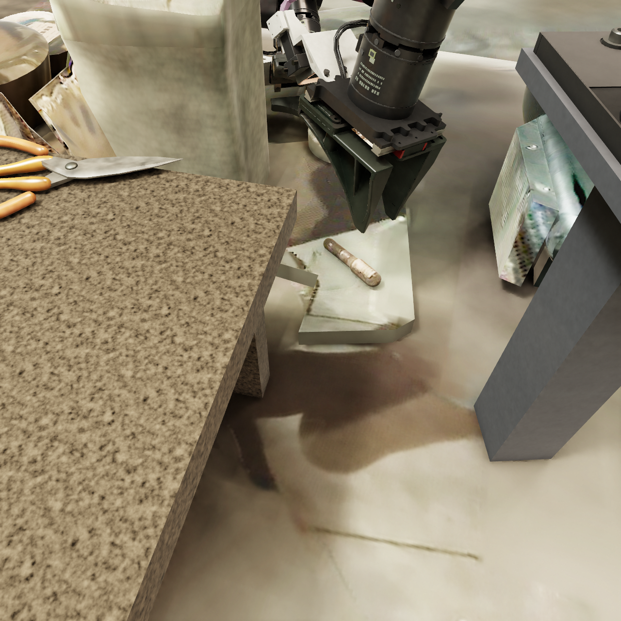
The distance from the camera to the orange handled scissors near (116, 167) comes out to 13.1 inches.
Point (65, 15) lies at roughly 14.5 inches from the camera.
The photo places the metal rod near (358, 264) at a depth of 20.1 inches.
